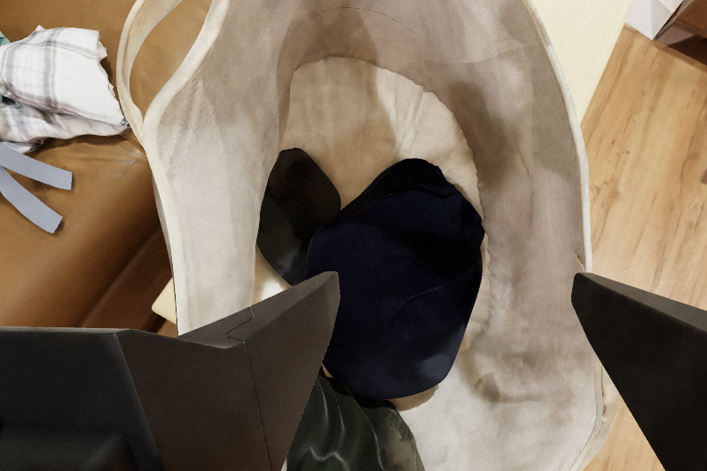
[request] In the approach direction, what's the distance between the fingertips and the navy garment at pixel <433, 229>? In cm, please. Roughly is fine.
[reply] 31 cm
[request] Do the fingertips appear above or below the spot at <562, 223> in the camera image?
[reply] below
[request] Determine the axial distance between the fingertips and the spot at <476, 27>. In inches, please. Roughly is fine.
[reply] 8 in
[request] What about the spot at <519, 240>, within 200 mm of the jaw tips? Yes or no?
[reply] no
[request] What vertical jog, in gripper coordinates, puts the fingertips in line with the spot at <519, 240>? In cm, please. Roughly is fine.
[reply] down 8 cm
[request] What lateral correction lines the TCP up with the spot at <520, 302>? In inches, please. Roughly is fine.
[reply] right 4 in
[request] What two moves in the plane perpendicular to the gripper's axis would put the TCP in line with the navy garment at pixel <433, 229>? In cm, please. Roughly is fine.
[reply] right 1 cm, down 8 cm
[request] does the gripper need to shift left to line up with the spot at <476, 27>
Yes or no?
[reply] no
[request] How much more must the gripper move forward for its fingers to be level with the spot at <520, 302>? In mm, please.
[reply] 237 mm
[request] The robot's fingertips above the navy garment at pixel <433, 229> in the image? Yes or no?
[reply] no
